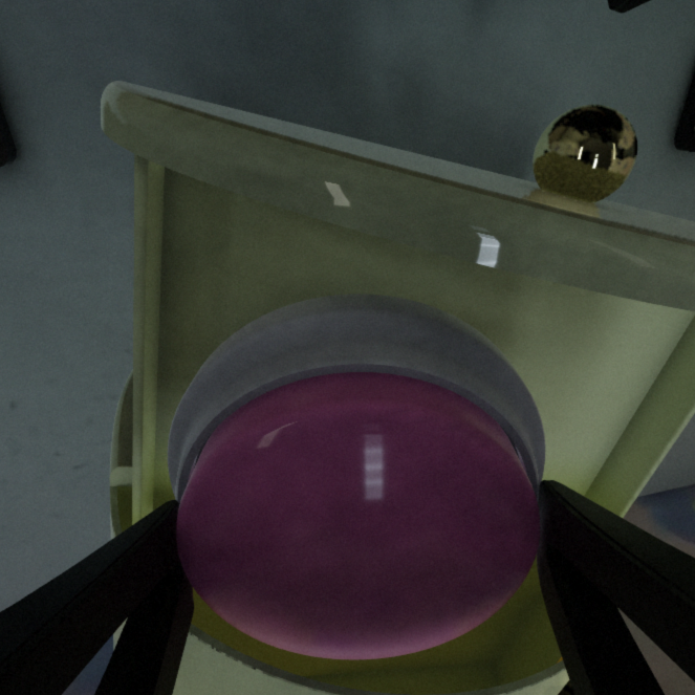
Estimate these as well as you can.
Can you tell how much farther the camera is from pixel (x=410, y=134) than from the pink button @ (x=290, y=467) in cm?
21.0 centimeters.

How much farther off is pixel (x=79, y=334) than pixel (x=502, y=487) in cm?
24.0 centimeters.

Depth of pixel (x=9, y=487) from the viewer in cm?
37.0 centimeters.

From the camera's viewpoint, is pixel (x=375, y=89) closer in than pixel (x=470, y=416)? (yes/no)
No.

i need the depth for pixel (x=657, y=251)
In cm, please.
6.2 centimeters.

